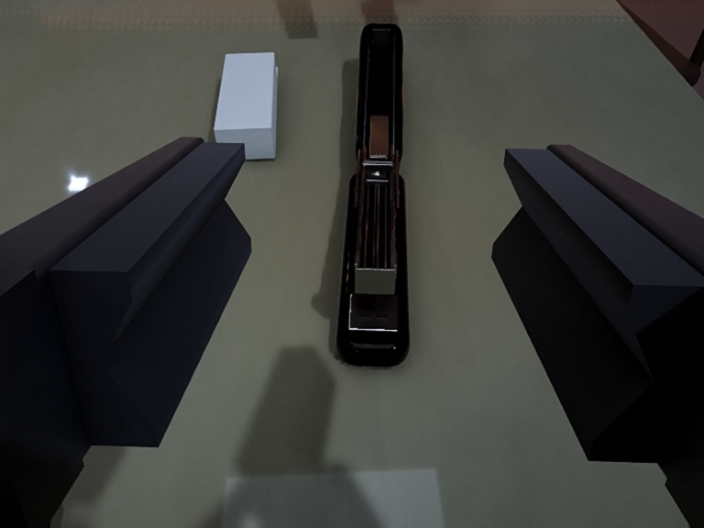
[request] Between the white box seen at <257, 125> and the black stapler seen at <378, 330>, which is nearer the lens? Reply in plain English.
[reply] For the black stapler seen at <378, 330> versus the white box seen at <257, 125>, closer to the camera is the black stapler.
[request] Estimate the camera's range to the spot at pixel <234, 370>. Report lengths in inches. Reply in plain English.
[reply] In this image, the depth of the spot at pixel <234, 370> is roughly 8.3 inches.
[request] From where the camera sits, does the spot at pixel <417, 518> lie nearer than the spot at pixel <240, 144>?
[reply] No
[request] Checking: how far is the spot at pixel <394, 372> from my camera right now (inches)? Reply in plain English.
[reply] The depth of the spot at pixel <394, 372> is 8.3 inches.
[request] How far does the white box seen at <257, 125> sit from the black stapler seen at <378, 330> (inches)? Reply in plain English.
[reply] The straight-line distance between the black stapler seen at <378, 330> and the white box seen at <257, 125> is 5.4 inches.
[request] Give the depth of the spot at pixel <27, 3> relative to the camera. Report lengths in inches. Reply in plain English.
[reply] The camera is separated from the spot at pixel <27, 3> by 17.3 inches.
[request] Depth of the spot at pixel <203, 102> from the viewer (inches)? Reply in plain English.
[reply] The depth of the spot at pixel <203, 102> is 13.4 inches.
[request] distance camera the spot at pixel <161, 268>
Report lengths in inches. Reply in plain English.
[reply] From where the picture was taken, the spot at pixel <161, 268> is about 2.5 inches away.
